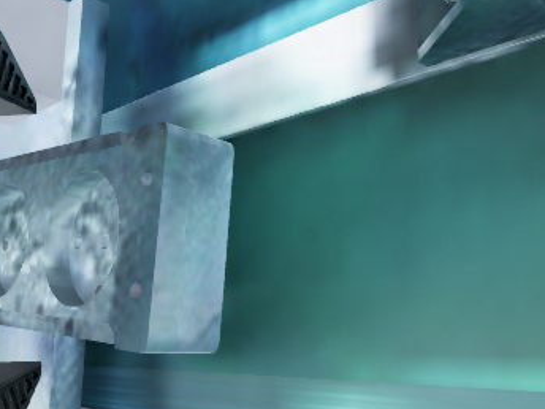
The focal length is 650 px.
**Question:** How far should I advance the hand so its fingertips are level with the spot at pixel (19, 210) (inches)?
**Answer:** Roughly 0.3in.

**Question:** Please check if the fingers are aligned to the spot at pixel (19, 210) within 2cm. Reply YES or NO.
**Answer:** YES.

